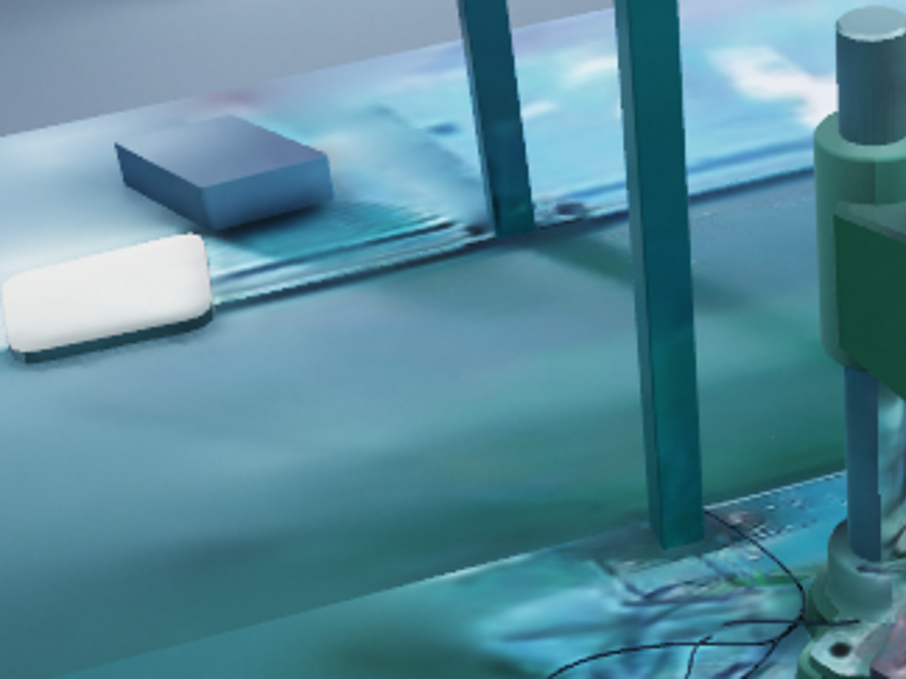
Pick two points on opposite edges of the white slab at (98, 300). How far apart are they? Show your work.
Real size ≈ 16.5 cm
Endpoints: (5, 320), (209, 278)
Size in pixels = sqrt((209 - 5)^2 + (320 - 278)^2) = 208 px
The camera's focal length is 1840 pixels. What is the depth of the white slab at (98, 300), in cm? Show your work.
Depth = focal length * real size / size in pixels = 1840 * 16.5 / 208 = 146.0 cm
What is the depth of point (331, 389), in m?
1.398
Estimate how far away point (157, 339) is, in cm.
148.1
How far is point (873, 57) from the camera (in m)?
0.922
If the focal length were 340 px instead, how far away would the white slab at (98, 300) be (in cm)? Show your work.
Depth = focal length * real size / size in pixels = 340 * 16.5 / 208 = 27.0 cm
